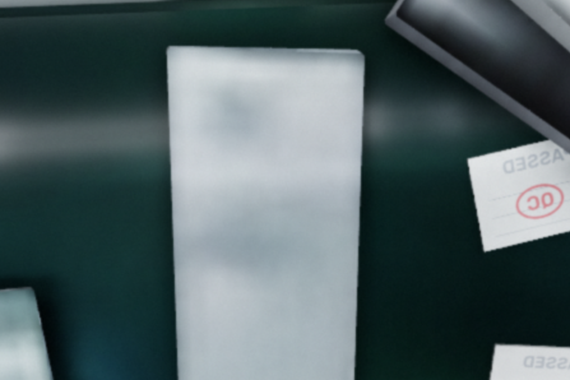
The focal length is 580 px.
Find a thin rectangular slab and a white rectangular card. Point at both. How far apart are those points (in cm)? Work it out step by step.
Thin rectangular slab: at (255, 131), depth: about 18.1 cm
White rectangular card: at (511, 202), depth: about 19.6 cm
Difference across the image: about 8.8 cm
Depth difference = 19.6 - 18.1 = 1.5 cm
Total distance = sqrt(difference across the image^2 + depth difference^2) = sqrt(8.8^2 + 1.5^2) = 8.9 cm
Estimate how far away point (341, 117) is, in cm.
18.2
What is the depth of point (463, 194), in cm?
19.6
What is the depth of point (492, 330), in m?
0.207
